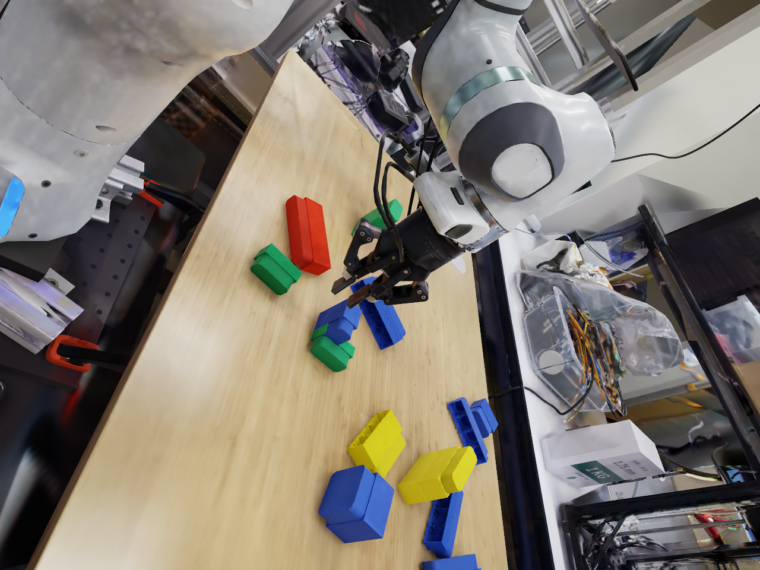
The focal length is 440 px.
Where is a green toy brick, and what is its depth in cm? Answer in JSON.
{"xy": [338, 357], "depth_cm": 64.2}
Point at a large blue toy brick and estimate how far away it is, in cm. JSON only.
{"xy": [367, 512], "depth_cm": 51.9}
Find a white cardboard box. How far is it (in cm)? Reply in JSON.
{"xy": [626, 458], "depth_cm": 96.3}
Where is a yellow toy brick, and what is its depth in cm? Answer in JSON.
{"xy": [411, 488], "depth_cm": 66.1}
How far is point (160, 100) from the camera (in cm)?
33.3
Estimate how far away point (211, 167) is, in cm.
133.1
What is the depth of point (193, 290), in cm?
53.1
